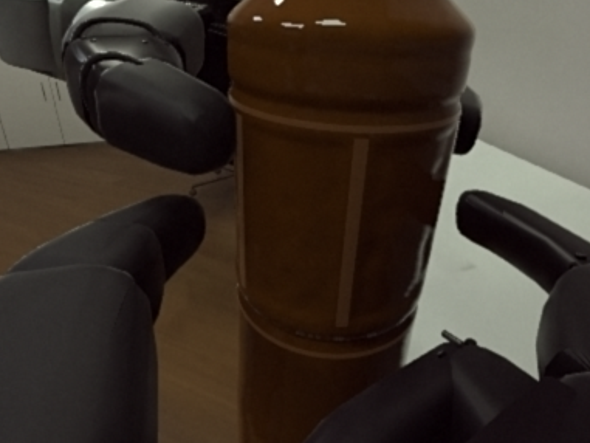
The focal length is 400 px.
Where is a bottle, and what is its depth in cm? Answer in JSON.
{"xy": [315, 127], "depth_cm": 8.4}
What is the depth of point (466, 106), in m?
0.115
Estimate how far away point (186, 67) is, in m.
0.137
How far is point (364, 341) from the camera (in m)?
0.110
